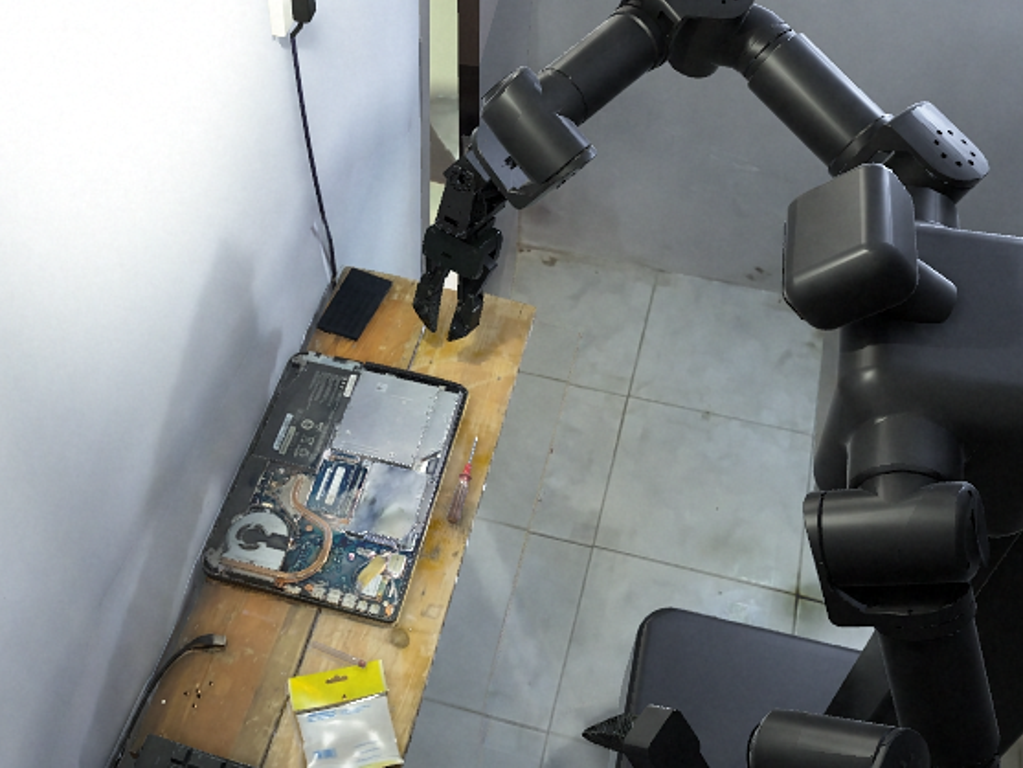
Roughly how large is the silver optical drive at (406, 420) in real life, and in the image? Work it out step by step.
Real size ≈ 12.8 cm
Opposite edges: (350, 402), (446, 434)
Size in pixels = sqrt((446 - 350)^2 + (434 - 402)^2) = 101 px
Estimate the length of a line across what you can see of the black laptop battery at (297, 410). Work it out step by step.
Real size ≈ 8.6 cm
Opposite edges: (275, 401), (338, 428)
Size in pixels = sqrt((338 - 275)^2 + (428 - 401)^2) = 69 px
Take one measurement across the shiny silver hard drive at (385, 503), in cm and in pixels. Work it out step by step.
Real size ≈ 7.3 cm
Opposite edges: (360, 495), (418, 515)
Size in pixels = sqrt((418 - 360)^2 + (515 - 495)^2) = 61 px
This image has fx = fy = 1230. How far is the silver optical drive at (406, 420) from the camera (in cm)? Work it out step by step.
Distance from the camera = focal length * real size / size in pixels = 1230 * 12.8 / 101 = 155.9 cm
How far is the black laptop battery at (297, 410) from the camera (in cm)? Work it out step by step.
Distance from the camera = focal length * real size / size in pixels = 1230 * 8.6 / 69 = 153.3 cm
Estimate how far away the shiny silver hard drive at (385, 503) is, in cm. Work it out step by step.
Distance from the camera = focal length * real size / size in pixels = 1230 * 7.3 / 61 = 147.2 cm
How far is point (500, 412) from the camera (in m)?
1.56
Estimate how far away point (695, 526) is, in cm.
276.5
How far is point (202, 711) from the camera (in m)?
1.30
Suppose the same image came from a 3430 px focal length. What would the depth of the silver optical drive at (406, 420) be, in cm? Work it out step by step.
Distance from the camera = focal length * real size / size in pixels = 3430 * 12.8 / 101 = 434.7 cm
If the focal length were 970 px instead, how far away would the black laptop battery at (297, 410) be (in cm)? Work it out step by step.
Distance from the camera = focal length * real size / size in pixels = 970 * 8.6 / 69 = 120.9 cm
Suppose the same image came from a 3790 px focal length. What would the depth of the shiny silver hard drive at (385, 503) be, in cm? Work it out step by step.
Distance from the camera = focal length * real size / size in pixels = 3790 * 7.3 / 61 = 453.6 cm
